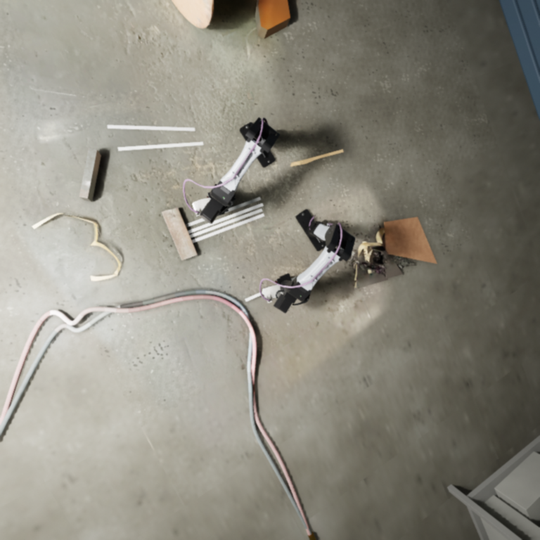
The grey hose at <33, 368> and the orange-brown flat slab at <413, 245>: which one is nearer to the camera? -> The grey hose
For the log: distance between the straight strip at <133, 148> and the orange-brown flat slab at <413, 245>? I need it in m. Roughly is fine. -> ~1.4m
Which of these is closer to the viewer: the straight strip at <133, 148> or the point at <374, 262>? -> The straight strip at <133, 148>
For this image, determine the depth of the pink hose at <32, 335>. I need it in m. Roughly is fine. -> ~1.2m
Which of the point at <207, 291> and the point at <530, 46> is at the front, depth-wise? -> The point at <207, 291>
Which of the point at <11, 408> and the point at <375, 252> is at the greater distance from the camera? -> The point at <375, 252>
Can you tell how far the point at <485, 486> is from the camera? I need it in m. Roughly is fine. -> ~1.7m
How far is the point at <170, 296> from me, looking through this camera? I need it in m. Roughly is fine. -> ~1.4m
